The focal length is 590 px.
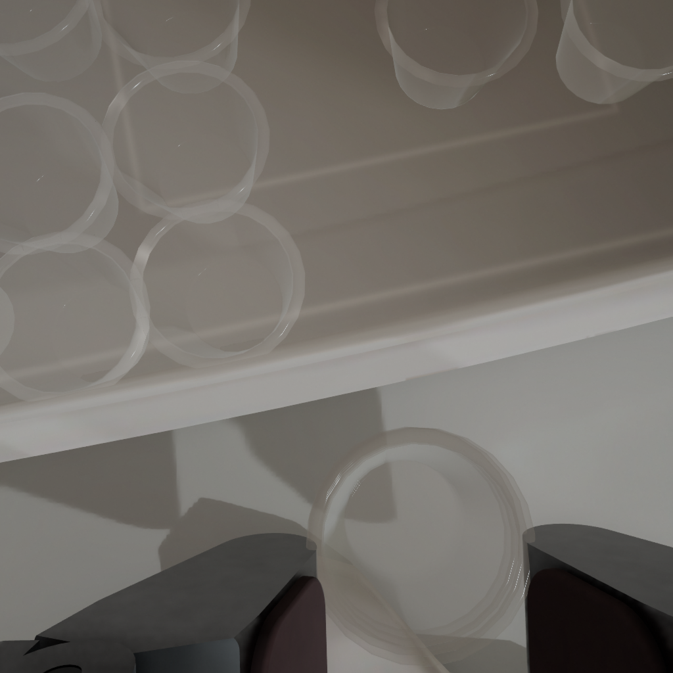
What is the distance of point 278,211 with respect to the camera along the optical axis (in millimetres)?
187

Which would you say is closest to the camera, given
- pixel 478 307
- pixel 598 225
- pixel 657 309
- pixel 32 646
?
pixel 32 646

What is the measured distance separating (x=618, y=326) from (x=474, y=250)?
0.236 feet

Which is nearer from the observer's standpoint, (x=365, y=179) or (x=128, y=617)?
(x=128, y=617)

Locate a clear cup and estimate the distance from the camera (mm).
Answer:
(225, 284), 182 mm

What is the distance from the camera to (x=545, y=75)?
194 millimetres

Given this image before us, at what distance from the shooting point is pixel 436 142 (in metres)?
0.191

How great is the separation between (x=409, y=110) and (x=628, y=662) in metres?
0.162

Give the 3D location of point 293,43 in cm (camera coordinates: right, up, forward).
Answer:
(-1.4, 9.7, 19.6)

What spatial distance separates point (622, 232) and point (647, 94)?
1.91 inches

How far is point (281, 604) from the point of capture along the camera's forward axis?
0.096m

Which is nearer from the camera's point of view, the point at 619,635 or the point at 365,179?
the point at 619,635

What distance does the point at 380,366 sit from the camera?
118 millimetres

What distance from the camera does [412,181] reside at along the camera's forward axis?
18.9cm

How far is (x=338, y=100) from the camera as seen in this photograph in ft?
0.632

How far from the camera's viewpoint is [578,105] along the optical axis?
193 millimetres

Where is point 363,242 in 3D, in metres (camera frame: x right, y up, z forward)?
(0.008, 0.030, 0.185)

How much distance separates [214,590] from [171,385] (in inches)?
1.66
